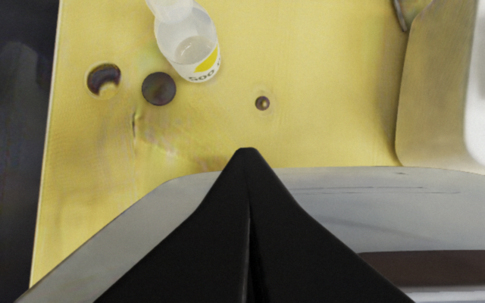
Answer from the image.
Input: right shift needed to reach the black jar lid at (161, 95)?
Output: no
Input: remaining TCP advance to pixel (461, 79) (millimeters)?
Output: Pixel (461, 79): 234 mm.
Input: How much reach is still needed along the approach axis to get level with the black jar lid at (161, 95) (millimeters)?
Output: 361 mm ahead.
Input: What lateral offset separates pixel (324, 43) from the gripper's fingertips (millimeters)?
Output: 110 mm to the right, more or less.
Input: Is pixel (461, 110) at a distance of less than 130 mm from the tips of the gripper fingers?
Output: no
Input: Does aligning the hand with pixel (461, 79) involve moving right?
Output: yes
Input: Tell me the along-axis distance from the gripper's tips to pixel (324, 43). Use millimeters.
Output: Looks like 409 mm.
